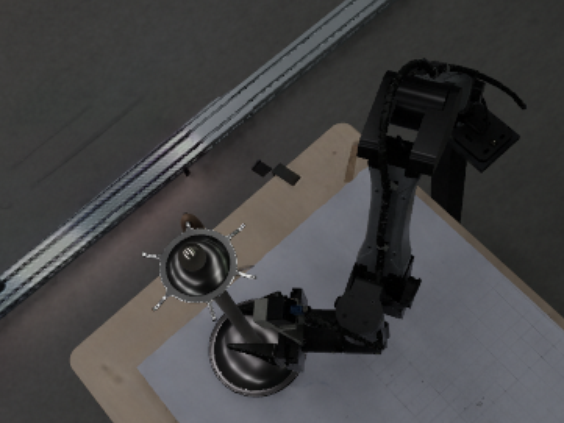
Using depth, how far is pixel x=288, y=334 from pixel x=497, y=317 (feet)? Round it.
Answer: 1 foot
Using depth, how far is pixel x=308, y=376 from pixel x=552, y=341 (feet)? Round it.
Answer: 1 foot
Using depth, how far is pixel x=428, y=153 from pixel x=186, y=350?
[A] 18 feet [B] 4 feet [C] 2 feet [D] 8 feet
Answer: [C] 2 feet
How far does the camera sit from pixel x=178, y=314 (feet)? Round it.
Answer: 4 feet
